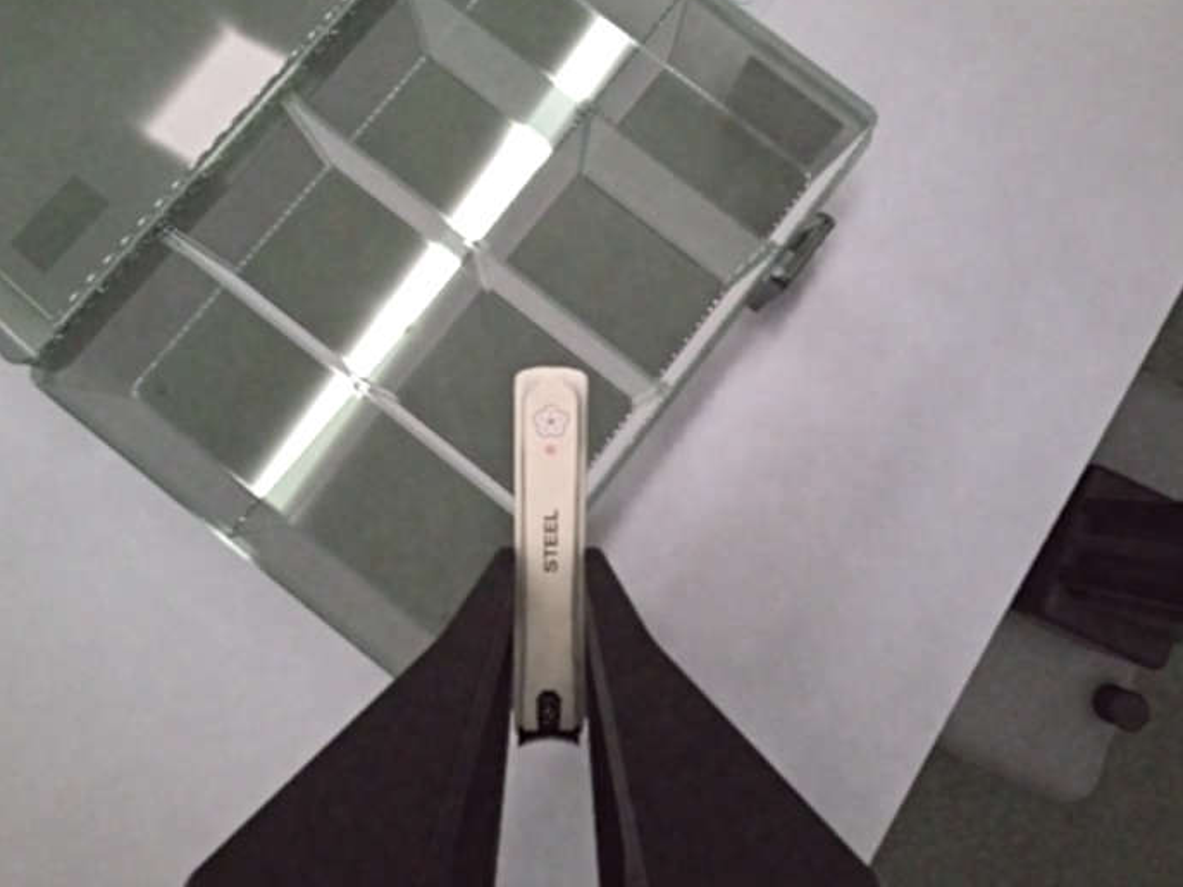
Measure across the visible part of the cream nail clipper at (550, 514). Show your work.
Physical size ≈ 6.7 cm
Opposite edges: (549, 740), (551, 368)
Size in the image = √((551 − 549)² + (740 − 368)²) = 372 px
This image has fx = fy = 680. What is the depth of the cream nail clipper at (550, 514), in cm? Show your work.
Distance from the camera = focal length × physical size ÷ size in the image = 680 × 6.7 ÷ 372 = 12.2 cm
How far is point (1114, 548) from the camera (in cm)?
58.7
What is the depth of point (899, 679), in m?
0.21
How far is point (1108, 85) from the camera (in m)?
0.23
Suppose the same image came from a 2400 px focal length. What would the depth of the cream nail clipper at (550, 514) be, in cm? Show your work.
Distance from the camera = focal length × physical size ÷ size in the image = 2400 × 6.7 ÷ 372 = 43.2 cm
